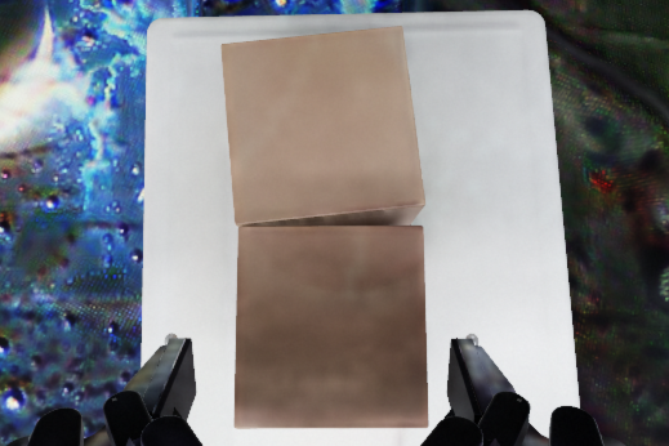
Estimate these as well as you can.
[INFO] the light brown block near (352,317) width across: 6 centimetres
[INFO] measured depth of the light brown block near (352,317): 19 centimetres
